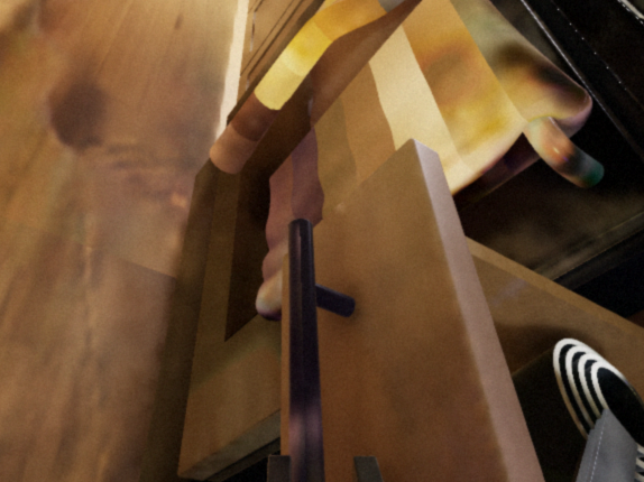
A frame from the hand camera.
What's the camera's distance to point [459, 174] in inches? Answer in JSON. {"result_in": 14.4}
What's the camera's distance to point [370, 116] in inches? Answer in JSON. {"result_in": 18.3}
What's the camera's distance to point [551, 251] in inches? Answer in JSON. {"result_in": 13.9}
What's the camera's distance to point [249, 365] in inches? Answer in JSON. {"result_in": 24.0}
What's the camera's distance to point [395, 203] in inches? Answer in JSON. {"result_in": 9.1}
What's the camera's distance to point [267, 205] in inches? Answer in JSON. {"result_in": 29.1}
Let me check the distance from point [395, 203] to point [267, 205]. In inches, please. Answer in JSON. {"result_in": 20.5}
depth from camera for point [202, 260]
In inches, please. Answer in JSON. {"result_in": 38.3}
